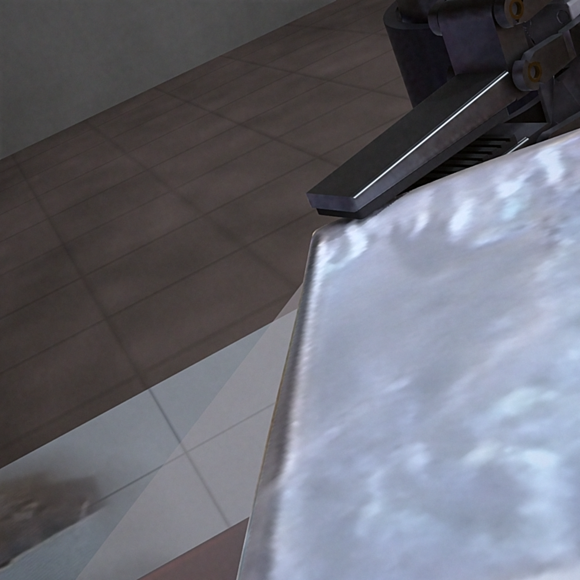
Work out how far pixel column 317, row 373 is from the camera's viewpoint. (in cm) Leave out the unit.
20.2
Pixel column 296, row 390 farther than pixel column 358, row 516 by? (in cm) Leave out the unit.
4.4
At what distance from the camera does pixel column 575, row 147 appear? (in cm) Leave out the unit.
24.6
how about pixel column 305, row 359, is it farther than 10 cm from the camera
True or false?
True
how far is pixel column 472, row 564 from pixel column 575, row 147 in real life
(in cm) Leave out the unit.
14.1
